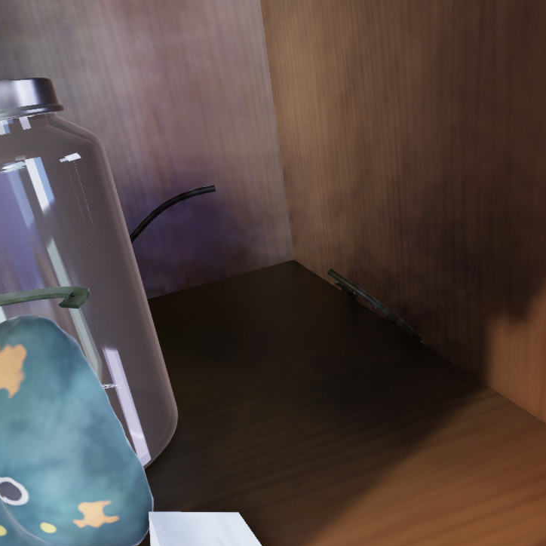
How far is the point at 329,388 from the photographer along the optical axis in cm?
25.8

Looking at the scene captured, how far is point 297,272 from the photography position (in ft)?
1.417

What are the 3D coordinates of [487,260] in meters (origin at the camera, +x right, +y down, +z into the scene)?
(0.094, -0.004, 0.226)

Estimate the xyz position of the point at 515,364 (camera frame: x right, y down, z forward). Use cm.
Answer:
(10.7, 4.2, 22.3)

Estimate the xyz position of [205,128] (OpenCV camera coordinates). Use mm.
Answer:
(-56, -114, 407)

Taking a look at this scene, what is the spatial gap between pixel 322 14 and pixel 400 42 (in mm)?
83

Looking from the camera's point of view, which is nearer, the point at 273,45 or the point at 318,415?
the point at 318,415

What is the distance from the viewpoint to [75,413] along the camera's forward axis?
14.1cm

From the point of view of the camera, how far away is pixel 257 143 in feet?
1.395

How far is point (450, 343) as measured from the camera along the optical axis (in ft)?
0.869

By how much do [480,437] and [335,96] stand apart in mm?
216

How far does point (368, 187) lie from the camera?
30.8cm

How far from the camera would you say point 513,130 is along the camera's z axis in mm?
198

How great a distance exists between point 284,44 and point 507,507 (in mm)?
326

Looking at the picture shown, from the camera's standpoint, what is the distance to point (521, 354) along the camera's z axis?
0.716ft

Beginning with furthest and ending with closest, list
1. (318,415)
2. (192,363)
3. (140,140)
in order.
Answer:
(140,140), (192,363), (318,415)

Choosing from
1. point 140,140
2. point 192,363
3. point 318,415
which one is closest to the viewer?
point 318,415

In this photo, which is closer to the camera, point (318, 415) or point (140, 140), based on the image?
point (318, 415)

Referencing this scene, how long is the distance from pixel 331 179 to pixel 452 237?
127 millimetres

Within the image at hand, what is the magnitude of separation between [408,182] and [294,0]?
0.160m

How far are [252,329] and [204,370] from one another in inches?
2.19

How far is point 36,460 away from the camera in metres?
0.140
